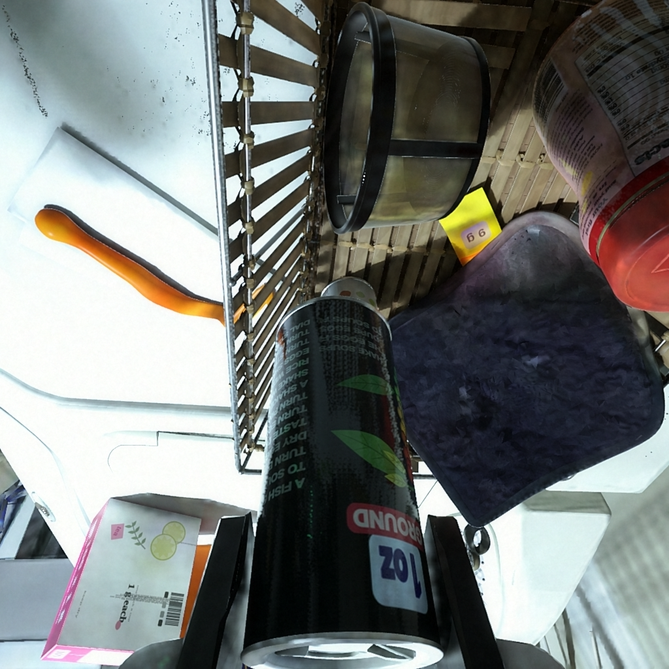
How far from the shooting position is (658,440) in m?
0.343

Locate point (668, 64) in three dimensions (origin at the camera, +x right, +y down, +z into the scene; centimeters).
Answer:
(11.9, -9.7, 15.1)

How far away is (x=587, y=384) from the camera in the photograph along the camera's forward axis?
0.868ft

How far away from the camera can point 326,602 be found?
2.95 inches

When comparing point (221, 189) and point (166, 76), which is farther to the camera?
point (166, 76)

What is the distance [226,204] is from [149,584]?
0.475m

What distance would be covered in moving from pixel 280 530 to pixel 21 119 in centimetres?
26.2

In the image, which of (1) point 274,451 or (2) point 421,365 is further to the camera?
(2) point 421,365

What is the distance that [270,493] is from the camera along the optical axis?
9.7 cm

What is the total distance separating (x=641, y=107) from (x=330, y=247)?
17.3cm

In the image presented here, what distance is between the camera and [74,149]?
0.769 feet

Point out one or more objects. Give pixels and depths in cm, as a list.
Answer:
- orange utensil (63, 232): 25.5 cm
- small yellow packet (469, 233): 27.0 cm
- small shaker (342, 490): 8.9 cm
- small mesh coffee filter (415, 87): 15.2 cm
- white laundry machine (176, 461): 44.3 cm

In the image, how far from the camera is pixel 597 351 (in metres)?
0.261

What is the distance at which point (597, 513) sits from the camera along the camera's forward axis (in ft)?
1.363

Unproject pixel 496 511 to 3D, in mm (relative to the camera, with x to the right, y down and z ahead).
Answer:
(116, 127, 303)

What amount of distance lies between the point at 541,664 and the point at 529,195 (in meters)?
0.251

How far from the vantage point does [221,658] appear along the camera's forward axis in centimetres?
7.5

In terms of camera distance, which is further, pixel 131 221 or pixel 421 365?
pixel 421 365
